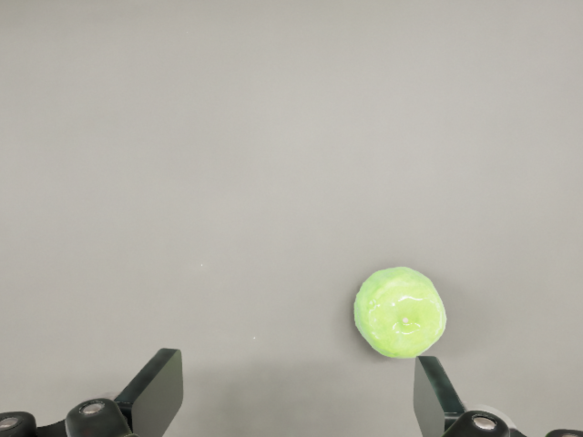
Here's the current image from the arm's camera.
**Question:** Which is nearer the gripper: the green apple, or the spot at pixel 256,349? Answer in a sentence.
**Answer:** The green apple sits closer.

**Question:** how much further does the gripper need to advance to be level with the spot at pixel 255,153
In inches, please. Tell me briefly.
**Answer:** About 9.5 in.

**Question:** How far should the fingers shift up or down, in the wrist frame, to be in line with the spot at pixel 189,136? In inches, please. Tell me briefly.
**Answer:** Target offset 4.2 in up.

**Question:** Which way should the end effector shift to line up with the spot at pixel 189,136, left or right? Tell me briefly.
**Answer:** Left, no doubt.

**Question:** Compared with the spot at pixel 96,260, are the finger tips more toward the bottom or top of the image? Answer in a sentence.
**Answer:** The finger tips are closer to the bottom edge than the spot at pixel 96,260.

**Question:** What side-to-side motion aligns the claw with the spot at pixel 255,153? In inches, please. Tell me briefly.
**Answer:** 2.4 in left, more or less.

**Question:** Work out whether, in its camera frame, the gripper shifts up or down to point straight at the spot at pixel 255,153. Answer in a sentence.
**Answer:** Go up.

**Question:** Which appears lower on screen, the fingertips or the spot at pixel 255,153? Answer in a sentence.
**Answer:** The fingertips are lower in the picture.

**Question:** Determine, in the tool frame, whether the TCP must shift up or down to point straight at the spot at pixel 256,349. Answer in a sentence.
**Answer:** It's down in the gripper's frame.

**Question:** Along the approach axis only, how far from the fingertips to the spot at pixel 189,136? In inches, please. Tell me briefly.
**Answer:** Estimated 9.5 in.

